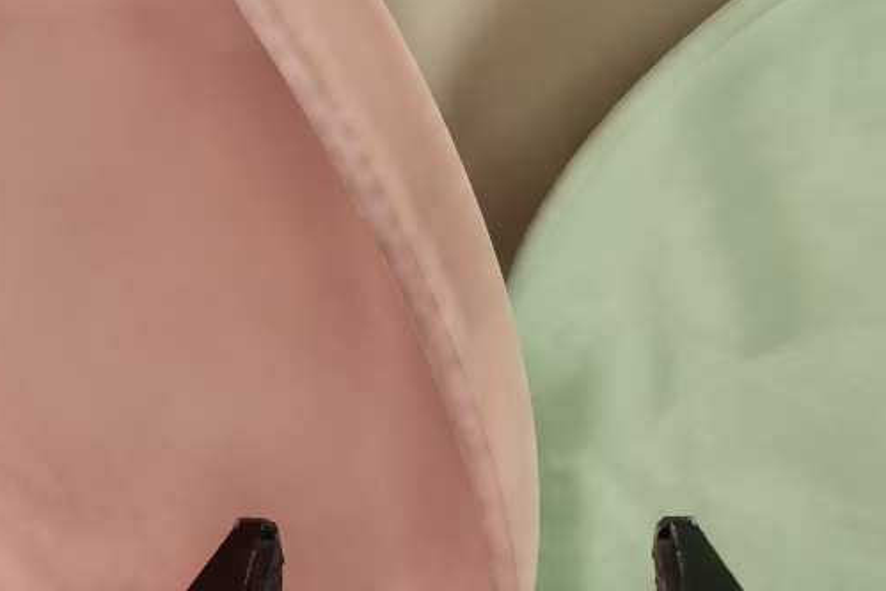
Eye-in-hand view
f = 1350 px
the spot at (87, 146) distance along gripper axis: 0.05 meters
the spot at (847, 142) sideways distance from gripper: 0.03 meters right
gripper lateral delta to the spot at (87, 146): 0.05 meters left
forward gripper travel left to the spot at (847, 142): 0.03 meters
